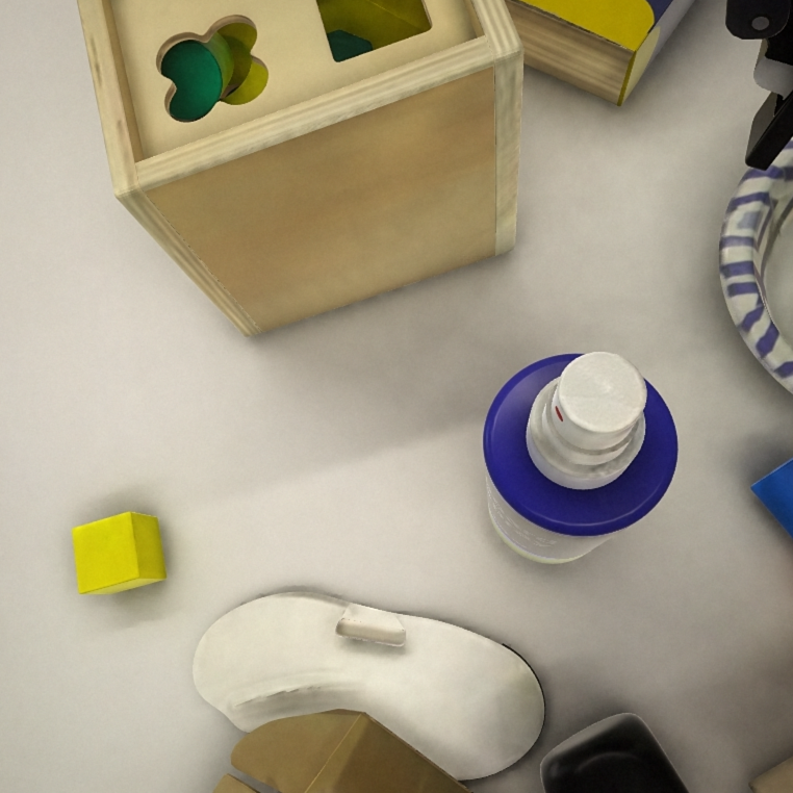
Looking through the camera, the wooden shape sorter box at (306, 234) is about 311 millimeters away.
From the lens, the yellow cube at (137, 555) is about 344 millimeters away.
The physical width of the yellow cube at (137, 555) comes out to 40 millimeters.
